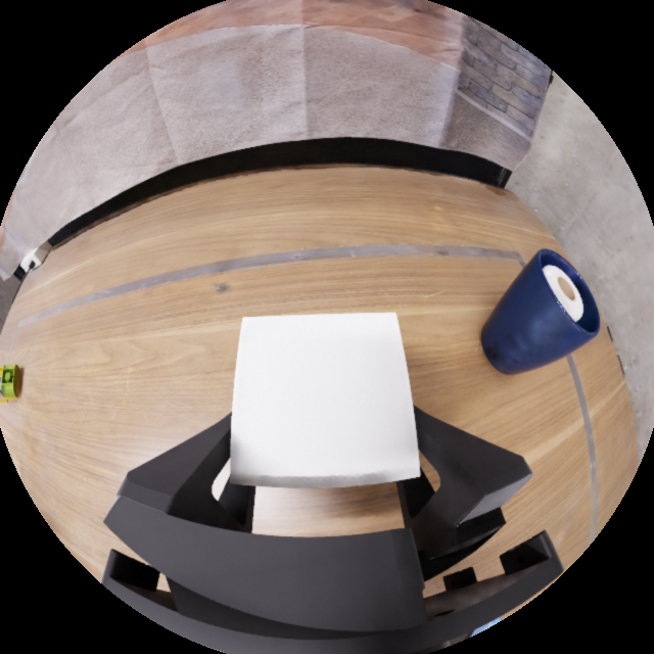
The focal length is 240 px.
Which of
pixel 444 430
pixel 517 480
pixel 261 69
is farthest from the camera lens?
pixel 261 69

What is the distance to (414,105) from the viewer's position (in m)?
0.24

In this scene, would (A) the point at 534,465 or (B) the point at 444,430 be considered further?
(A) the point at 534,465

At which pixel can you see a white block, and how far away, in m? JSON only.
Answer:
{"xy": [307, 384], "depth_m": 0.080}

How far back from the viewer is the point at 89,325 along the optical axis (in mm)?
202

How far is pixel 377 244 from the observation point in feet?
0.86

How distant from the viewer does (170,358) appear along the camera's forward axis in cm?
18.9

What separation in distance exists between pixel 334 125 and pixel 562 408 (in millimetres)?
494

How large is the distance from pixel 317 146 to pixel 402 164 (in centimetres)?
18.5

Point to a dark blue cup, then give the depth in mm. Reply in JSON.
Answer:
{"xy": [526, 339], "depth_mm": 133}

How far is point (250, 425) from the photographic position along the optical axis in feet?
0.24

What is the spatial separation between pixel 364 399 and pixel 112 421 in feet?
0.81

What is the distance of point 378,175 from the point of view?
1.178 feet

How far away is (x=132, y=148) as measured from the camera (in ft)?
0.71

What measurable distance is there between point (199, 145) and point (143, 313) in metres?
0.28

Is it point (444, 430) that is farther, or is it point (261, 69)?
point (261, 69)

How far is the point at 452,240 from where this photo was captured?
0.903 ft

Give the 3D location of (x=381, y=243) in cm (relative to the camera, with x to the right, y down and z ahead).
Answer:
(6.5, -9.9, 26.3)

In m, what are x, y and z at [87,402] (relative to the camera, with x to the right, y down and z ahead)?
(-0.270, 0.085, 0.156)
